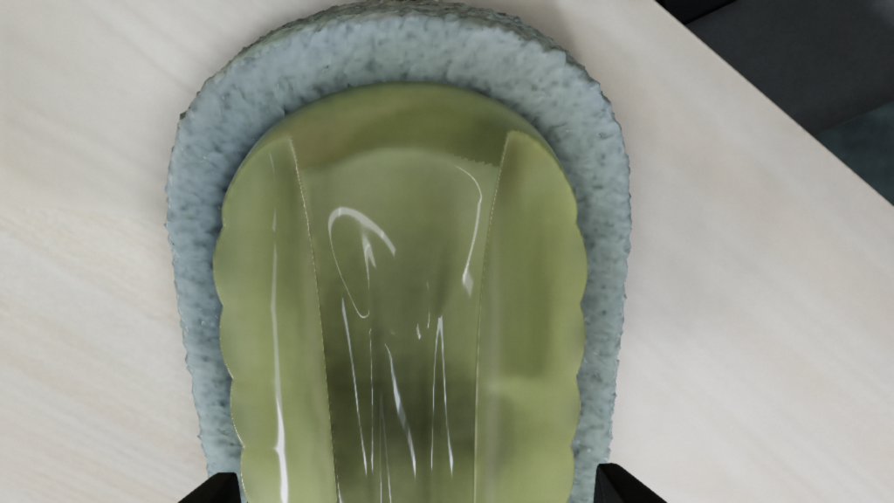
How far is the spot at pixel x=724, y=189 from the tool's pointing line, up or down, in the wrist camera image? 0.03 m up
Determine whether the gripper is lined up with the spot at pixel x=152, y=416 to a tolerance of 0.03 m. no
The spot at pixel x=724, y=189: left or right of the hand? right
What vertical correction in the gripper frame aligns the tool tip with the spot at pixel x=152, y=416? 0.02 m down
